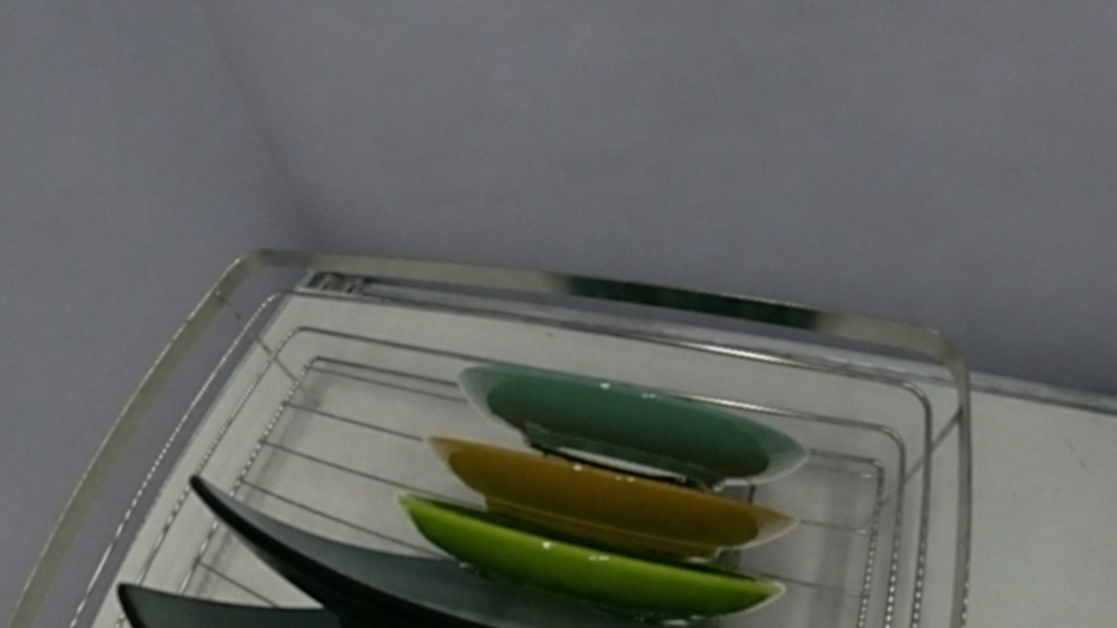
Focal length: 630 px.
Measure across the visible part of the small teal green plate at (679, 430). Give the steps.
Physical size: about 13.1 cm
Edge pixels: (464, 394), (796, 468)
Size in the image = sqrt((796 - 464)^2 + (468 - 394)^2) = 340 px
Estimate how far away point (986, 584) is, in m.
0.275
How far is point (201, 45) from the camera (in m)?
0.348
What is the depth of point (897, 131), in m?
0.289
